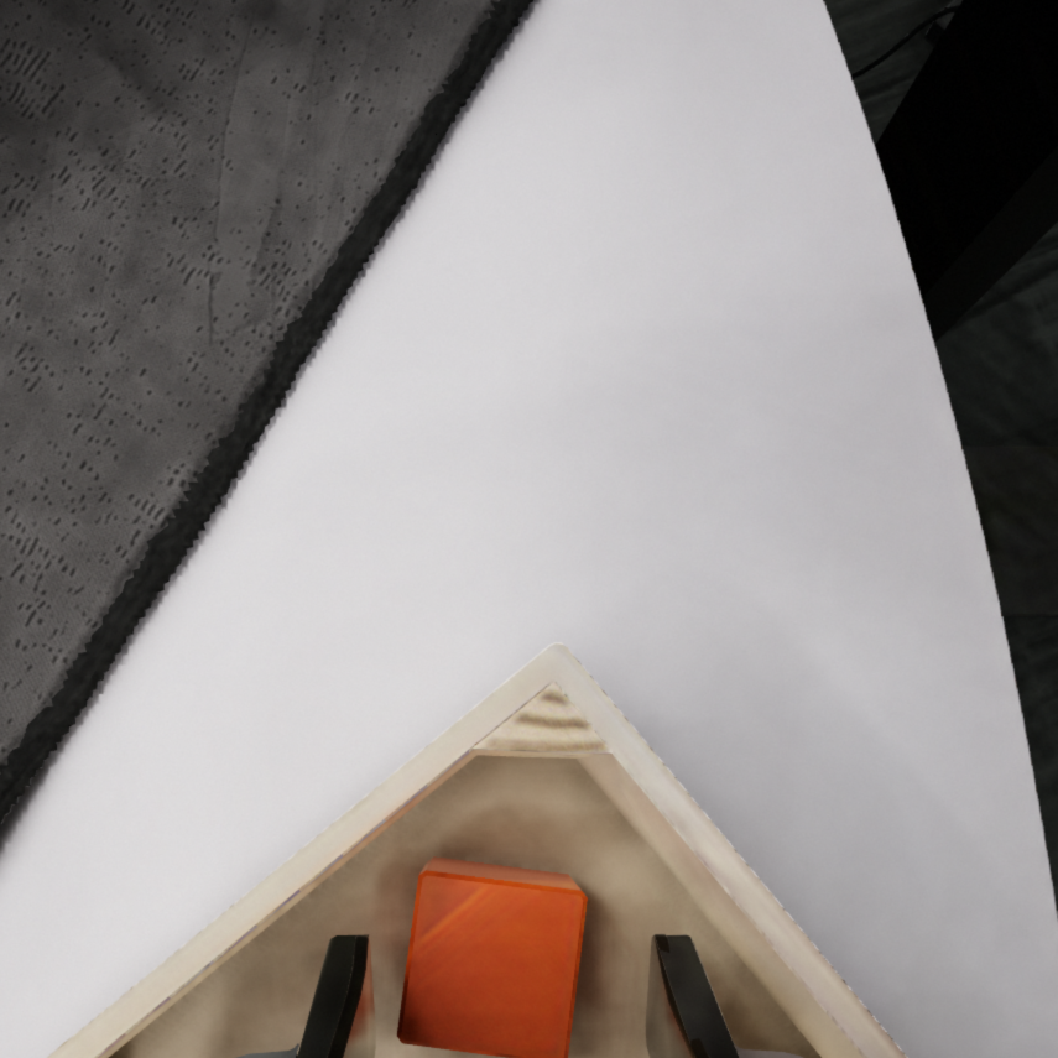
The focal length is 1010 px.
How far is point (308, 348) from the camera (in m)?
0.207
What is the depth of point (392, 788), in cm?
14.0
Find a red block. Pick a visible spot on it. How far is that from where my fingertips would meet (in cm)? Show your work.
Where the fingertips would meet: pixel (509, 976), depth ≈ 16.9 cm
Red block: pixel (490, 1000), depth ≈ 16.6 cm
Forward = object depth − fingertip depth = 16.6 − 16.9 = -0.3 cm
Right of the fingertips ≈ -0.3 cm
Down from the fingertips ≈ 0.3 cm
Distance = √(forward² + right² + down²) = √((-0.3)² + (-0.3)² + 0.3²) = 0.5 cm
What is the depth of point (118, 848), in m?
0.201
